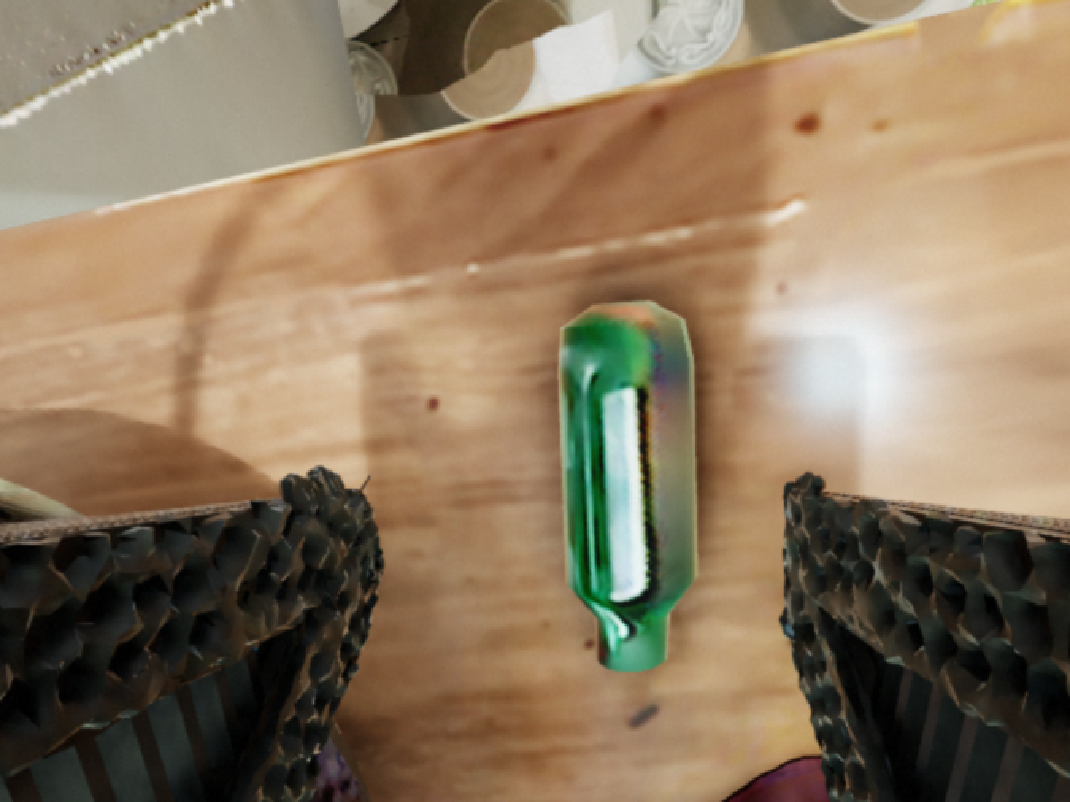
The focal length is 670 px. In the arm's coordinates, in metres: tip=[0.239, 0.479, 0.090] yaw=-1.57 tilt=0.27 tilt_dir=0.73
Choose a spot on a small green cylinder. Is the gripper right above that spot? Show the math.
Small green cylinder: pixel (638, 515)
Where the gripper would land: (619, 480)
Gap right in the image: about 0.004 m
Gap up in the image: about -0.007 m
Image right, in the arm's axes = (cos(yaw), sin(yaw)) = (cos(-1.57), sin(-1.57)) = (0.001, -1.000)
Image up, in the arm's axes = (-sin(yaw), cos(yaw)) = (1.000, 0.001)
Move = gap right * image right + gap up * image up = 0.004 * (0.001, -1.000) + (-0.007) * (1.000, 0.001) = (-0.007, -0.004) m
Target = tip + move = (0.239, 0.479) + (-0.007, -0.004) = (0.232, 0.475) m
Distance to move = sqrt((-0.007)^2 + (-0.004)^2) = 0.008 m
Lined up (within 0.02 m)? 0.008 < 0.02, so yes
